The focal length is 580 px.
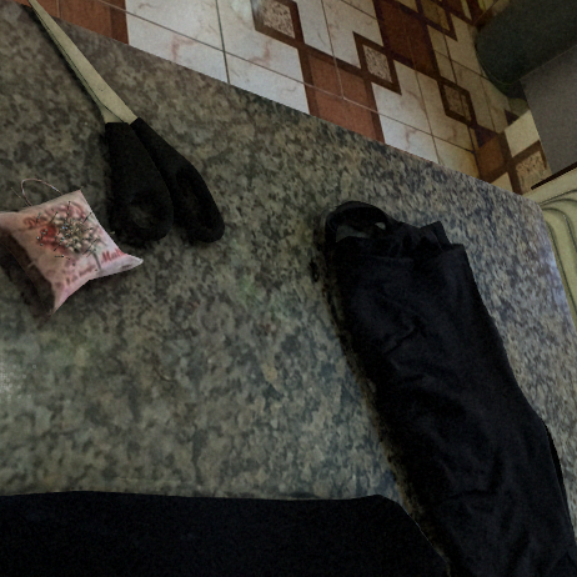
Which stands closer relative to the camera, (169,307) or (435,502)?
(169,307)

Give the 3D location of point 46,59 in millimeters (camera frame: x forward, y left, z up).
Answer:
(408, 166, 155)

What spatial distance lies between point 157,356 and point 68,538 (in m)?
0.12

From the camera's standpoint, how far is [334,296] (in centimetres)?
48.9

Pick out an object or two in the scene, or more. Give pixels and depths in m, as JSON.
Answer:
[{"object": "folded black garment", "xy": [387, 297], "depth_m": 0.505}, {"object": "pink pincushion", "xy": [59, 270], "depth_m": 0.329}, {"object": "black-handled scissors", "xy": [139, 174], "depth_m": 0.402}]

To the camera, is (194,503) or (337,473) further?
(337,473)

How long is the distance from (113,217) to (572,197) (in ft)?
4.97

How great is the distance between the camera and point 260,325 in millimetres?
434

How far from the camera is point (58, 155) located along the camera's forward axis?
0.38 m

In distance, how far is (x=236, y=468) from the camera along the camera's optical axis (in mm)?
374

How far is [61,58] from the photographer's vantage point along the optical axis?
1.364 ft

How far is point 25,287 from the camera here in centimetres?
33.4

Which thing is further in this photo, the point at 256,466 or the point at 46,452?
the point at 256,466

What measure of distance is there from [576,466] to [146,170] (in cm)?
54.7

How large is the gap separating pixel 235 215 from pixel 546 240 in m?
0.50

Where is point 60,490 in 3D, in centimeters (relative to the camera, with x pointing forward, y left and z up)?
(30.1, 12.5, -11.0)

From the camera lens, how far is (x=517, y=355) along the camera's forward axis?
2.111ft

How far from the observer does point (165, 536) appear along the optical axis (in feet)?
1.06
